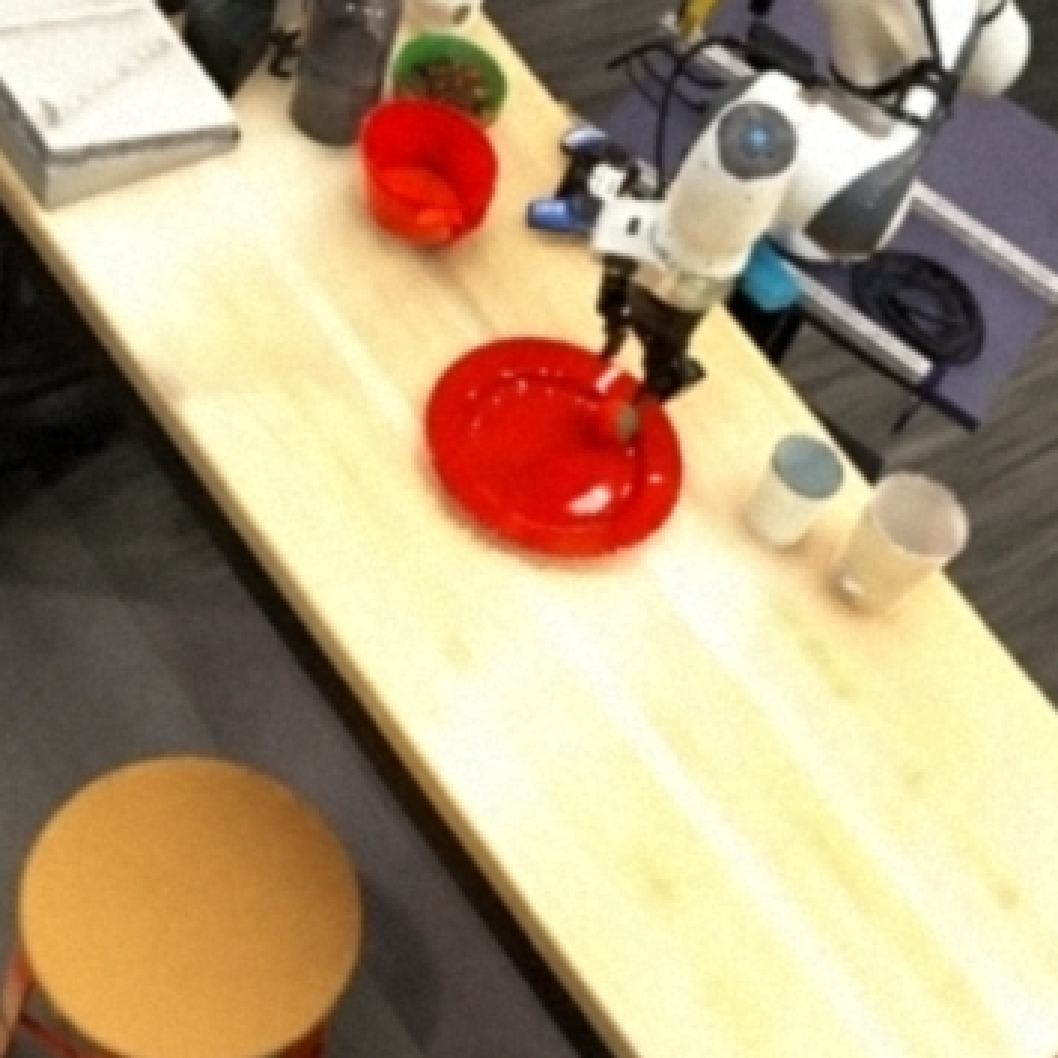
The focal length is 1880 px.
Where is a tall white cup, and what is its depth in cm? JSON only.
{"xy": [916, 540], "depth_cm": 186.2}
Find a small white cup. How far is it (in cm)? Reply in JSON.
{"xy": [800, 463], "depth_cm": 185.4}
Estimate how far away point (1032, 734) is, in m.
1.855
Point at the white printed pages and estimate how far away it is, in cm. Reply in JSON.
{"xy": [186, 114], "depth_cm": 183.9}
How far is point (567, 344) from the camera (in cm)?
187.8
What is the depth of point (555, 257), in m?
1.960
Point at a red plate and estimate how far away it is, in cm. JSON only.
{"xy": [508, 397], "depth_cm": 185.2}
